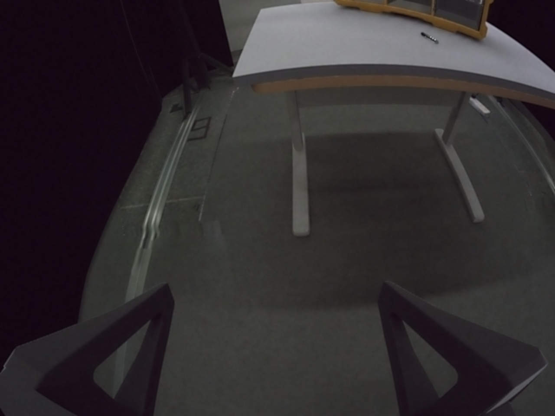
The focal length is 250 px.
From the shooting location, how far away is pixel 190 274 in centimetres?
82.9

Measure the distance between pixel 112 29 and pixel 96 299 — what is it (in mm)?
1288

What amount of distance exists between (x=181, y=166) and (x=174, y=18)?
0.93 metres

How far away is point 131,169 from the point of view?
116.4 centimetres

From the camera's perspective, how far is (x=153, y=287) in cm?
9.3

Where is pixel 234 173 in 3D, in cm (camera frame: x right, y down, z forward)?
(-18.8, -14.8, 105.1)

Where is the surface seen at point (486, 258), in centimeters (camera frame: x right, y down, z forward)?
(76.2, 18.3, 65.4)

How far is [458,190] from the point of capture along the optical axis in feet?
2.69

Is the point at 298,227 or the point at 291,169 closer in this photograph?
the point at 298,227

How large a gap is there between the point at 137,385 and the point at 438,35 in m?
0.64

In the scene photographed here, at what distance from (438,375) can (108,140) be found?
159.5 centimetres

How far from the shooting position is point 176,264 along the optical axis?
2.820 feet

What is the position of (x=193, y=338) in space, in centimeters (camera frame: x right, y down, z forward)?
(-27.7, 43.1, 69.9)

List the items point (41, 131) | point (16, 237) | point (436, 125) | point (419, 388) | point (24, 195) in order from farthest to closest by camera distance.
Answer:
point (436, 125) → point (41, 131) → point (24, 195) → point (16, 237) → point (419, 388)

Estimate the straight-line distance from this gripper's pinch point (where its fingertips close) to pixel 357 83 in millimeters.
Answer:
323

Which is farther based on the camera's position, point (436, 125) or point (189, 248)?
point (436, 125)

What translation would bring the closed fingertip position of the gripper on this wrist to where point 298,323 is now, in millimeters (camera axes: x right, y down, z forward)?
(63, 311, 579)

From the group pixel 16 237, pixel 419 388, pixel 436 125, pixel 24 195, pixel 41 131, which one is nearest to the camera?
pixel 419 388

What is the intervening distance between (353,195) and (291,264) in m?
0.35

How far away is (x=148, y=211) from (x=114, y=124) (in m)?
0.48

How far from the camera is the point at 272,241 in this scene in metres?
0.85

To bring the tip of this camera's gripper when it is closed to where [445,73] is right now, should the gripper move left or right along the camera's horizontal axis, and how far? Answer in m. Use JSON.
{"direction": "right", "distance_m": 0.256}

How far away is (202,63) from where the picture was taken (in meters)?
1.38

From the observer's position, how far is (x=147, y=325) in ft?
2.43

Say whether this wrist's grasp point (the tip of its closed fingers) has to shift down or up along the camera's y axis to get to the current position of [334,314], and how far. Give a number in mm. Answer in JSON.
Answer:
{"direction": "down", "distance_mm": 283}

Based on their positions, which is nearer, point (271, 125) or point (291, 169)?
point (291, 169)

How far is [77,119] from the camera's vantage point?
73.4 centimetres
